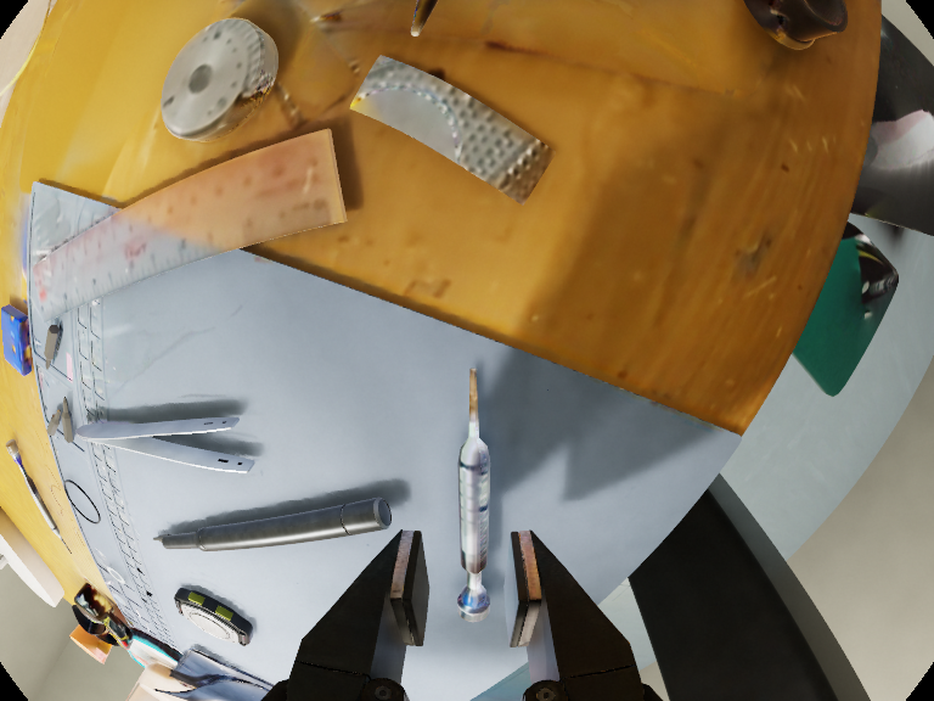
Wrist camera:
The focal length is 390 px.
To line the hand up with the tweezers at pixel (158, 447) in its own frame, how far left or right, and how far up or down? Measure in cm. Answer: left: 10.9 centimetres, then up: 1.9 centimetres
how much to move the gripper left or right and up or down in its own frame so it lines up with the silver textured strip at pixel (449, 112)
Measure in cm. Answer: left: 0.4 centimetres, then up: 11.0 centimetres
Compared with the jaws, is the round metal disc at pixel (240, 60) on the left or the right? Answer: left
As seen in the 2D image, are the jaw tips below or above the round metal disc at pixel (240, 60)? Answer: below
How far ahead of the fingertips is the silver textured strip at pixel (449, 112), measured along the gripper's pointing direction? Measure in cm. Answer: 2.3 centimetres
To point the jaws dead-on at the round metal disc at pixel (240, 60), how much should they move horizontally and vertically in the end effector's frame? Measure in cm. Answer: left: 5.3 centimetres, then up: 12.9 centimetres
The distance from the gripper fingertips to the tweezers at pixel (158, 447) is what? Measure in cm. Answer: 11.2 centimetres
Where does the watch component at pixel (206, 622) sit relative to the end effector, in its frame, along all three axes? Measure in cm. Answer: left: 14.2 centimetres, then down: 10.0 centimetres, then forward: 0.9 centimetres
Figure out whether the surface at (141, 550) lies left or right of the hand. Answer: left
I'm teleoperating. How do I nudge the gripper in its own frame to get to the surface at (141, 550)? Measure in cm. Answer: left: 17.7 centimetres, then down: 6.4 centimetres, then forward: 2.2 centimetres
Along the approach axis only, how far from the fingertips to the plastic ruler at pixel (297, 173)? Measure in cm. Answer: 2.0 centimetres
